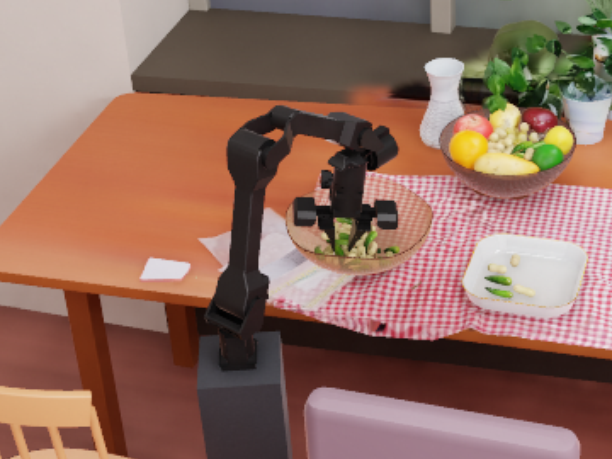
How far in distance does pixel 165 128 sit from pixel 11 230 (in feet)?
1.512

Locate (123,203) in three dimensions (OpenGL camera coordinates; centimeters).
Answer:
(-36.6, 5.3, -287.4)

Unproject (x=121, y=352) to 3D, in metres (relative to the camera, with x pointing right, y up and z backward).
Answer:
(-0.472, -0.316, -3.675)

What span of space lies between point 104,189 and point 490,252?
0.812 metres

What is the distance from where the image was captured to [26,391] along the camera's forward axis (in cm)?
212.6

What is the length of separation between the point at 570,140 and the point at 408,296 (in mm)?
468

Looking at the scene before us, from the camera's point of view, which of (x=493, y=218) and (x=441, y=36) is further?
(x=441, y=36)

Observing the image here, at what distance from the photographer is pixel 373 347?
3.591m

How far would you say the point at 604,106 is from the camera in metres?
2.885

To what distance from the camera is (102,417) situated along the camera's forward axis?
3159 millimetres

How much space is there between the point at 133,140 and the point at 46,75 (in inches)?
16.87

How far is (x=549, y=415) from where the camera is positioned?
3.377 meters

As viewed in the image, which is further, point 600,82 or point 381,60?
point 381,60

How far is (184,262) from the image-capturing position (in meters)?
2.679

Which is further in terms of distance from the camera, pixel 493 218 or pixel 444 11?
pixel 444 11

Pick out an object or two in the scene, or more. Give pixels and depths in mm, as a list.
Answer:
- white textured vase (439, 79): 2893 mm
- white square dish (558, 288): 2536 mm

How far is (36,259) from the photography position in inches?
107.43

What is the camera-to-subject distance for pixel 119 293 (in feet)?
8.679
